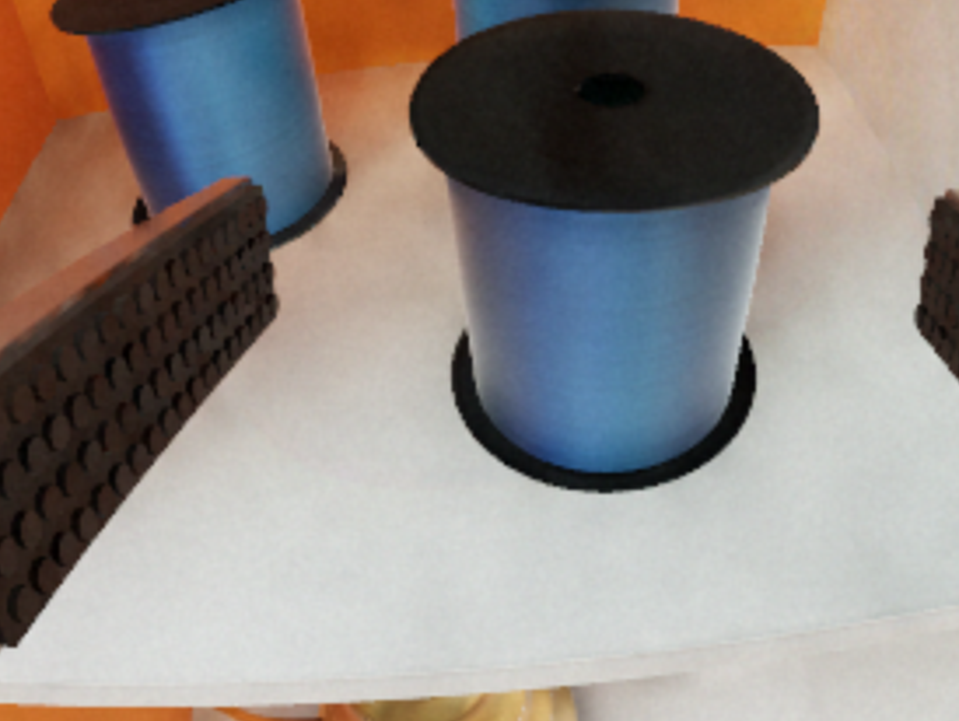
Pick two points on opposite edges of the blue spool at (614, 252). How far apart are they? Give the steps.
True size ≈ 12.8 cm
Edges: (614, 11), (614, 493)
Size in pixels = 493 - 11 = 482 px
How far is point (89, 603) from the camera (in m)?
0.208
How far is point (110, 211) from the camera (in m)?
0.315
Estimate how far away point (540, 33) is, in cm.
20.7
